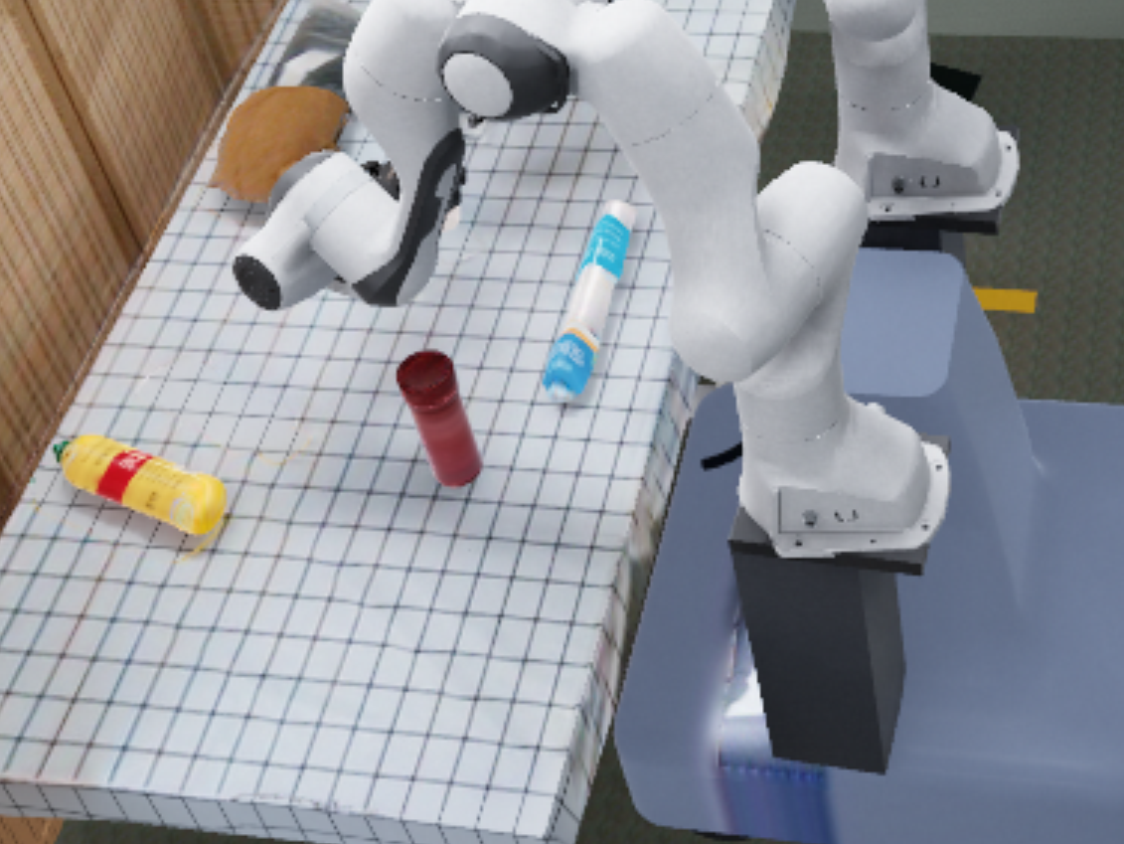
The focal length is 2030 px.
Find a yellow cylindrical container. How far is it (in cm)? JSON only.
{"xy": [162, 481], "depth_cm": 223.9}
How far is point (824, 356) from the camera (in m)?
1.985
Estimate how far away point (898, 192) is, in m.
2.419
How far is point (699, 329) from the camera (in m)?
1.850
